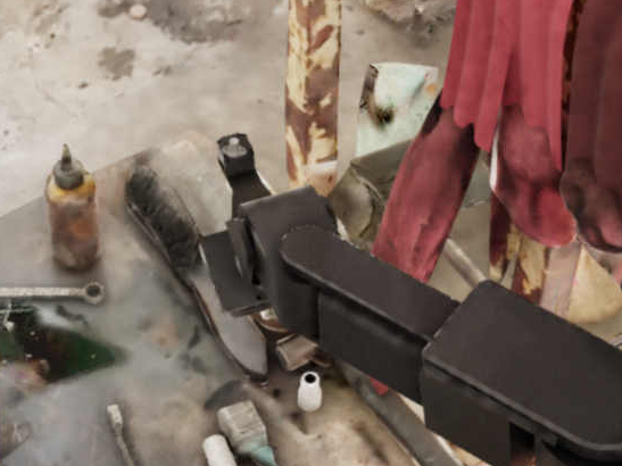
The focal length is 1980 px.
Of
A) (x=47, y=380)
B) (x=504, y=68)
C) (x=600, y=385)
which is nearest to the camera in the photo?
(x=600, y=385)

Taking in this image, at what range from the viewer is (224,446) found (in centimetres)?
173.1

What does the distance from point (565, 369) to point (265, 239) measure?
0.263 meters

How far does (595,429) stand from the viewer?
130.6 cm

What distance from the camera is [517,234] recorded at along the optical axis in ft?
5.150

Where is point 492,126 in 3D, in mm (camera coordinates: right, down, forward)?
(134, -78, 1461)

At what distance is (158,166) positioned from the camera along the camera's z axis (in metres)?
1.965

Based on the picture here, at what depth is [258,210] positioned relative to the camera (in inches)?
58.85

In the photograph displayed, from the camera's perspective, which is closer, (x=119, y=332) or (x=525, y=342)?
(x=525, y=342)

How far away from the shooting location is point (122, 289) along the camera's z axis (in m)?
1.865

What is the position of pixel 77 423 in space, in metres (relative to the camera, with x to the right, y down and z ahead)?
(-0.208, 0.170, 1.767)

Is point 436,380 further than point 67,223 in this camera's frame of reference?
No

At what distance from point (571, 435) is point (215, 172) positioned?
0.735 m

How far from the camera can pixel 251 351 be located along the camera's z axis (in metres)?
1.806

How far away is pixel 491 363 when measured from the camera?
4.416ft

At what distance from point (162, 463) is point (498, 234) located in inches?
14.95

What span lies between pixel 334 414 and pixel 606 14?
0.611 meters
